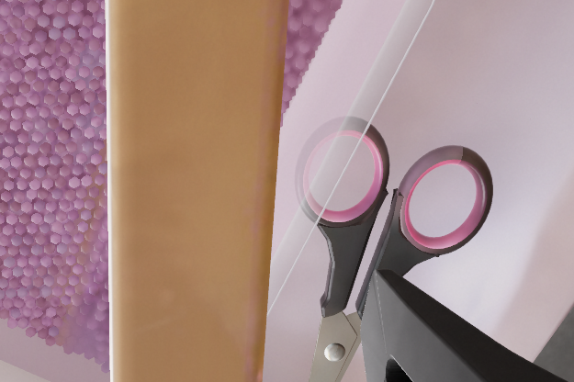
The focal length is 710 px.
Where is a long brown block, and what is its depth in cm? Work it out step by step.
Pixel: (174, 61)
Edge pixels: (108, 215), (273, 215)
Size in pixels = 273 − 108 = 165 px
Actual size ≈ 3.3 cm
Depth = focal length × actual size / size in pixels = 710 × 3.3 / 165 = 14.2 cm
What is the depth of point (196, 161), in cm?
13.8
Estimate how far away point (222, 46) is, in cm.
13.0
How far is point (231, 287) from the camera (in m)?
0.146
